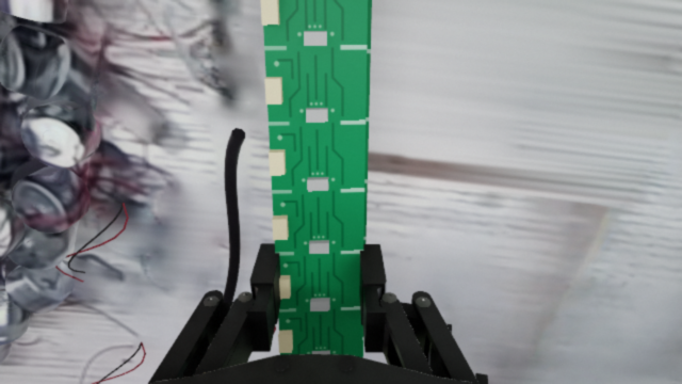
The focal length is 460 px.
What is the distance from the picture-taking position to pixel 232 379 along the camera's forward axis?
0.11 m

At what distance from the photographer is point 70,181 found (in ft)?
0.57

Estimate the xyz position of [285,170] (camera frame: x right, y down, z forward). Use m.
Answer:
(-0.018, -0.007, 0.147)

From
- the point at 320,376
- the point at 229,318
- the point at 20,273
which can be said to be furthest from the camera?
the point at 20,273

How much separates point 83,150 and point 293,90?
0.09m

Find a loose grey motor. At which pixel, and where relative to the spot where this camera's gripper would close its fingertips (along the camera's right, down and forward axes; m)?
(47,56), offset (-0.096, -0.075, -0.003)

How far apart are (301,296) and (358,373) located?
0.06m

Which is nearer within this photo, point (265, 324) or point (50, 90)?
point (265, 324)

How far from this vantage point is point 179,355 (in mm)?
121

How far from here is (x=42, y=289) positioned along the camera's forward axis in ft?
0.65

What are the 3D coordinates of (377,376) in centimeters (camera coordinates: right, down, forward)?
(0.9, 4.4, 11.0)

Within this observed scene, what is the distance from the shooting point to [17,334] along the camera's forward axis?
20.3 cm

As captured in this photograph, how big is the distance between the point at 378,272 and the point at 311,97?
6.0cm

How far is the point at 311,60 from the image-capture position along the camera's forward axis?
138 mm

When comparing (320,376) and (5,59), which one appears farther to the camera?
(5,59)

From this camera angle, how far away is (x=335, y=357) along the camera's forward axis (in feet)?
0.38

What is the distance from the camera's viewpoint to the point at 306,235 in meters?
0.16

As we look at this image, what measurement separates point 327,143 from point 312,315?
2.51 inches
